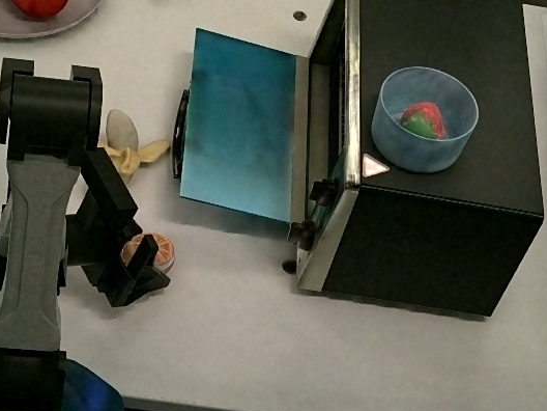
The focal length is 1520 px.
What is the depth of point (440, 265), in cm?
174.9
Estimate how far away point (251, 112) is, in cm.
189.6
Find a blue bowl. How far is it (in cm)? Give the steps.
Location: (401, 85)
Opposite edges: (398, 165), (445, 72)
Size in pixels = √((445 − 398)² + (165 − 72)²) = 104 px
True size ≈ 12.2 cm
Distance from the camera = focal length × true size ÷ size in pixels = 1520 × 12.2 ÷ 104 = 178.3 cm
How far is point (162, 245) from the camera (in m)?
1.760
